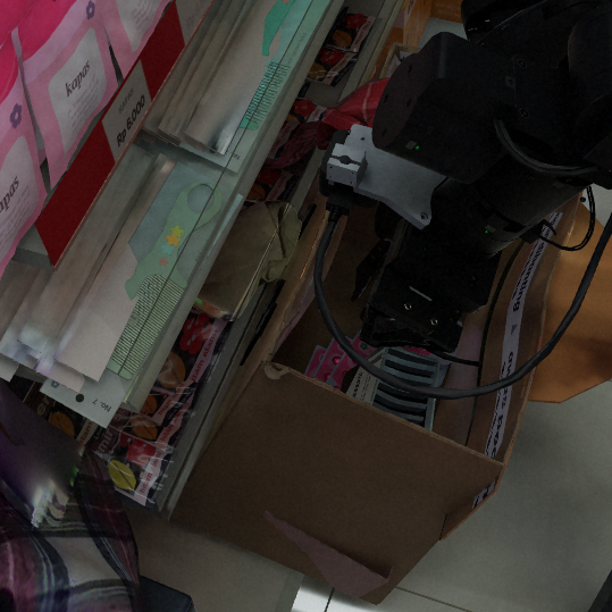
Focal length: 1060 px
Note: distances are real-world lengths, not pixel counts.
The point at (460,372) and the point at (218,17) are 21.9in apart.
In camera coordinates, the point at (597,604) has a depth of 49.5in.
The point at (460,372) appears at a camera distance of 53.6in.
A straight line from the point at (175,91) to the point at (50,367) would be 12.3in long.
From the point at (597,604) to the point at (69,261) it is 30.1in.
Judging by eye, the point at (175,91) is 39.3in from the camera.
